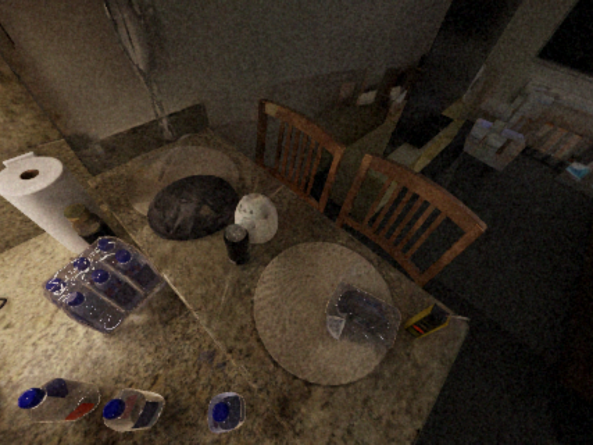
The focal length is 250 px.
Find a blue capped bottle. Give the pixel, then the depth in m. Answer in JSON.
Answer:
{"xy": [60, 395], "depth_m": 0.499}

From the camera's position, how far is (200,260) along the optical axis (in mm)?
718

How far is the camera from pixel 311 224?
0.828 meters

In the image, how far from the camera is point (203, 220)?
0.739 meters

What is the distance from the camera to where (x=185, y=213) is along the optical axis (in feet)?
2.377

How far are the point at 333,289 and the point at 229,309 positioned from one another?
28.0cm

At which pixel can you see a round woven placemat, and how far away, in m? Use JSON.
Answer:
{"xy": [302, 289], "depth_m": 0.684}

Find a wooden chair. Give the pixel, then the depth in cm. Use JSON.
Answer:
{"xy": [279, 111], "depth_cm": 108.8}

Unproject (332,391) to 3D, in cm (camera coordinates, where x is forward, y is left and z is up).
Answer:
(55.4, -7.9, -37.4)

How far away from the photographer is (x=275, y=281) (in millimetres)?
693

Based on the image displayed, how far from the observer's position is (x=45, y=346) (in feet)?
2.170

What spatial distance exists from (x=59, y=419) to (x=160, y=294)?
319 millimetres

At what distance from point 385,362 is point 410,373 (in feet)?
0.197

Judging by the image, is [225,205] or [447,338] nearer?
[447,338]

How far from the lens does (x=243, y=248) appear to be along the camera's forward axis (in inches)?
25.65

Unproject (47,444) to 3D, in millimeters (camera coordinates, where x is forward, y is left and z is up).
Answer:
(553, 544, -485)

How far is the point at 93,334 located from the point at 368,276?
2.547ft

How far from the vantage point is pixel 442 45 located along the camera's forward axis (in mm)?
1251

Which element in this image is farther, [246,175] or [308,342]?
[246,175]

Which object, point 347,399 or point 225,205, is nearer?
point 347,399
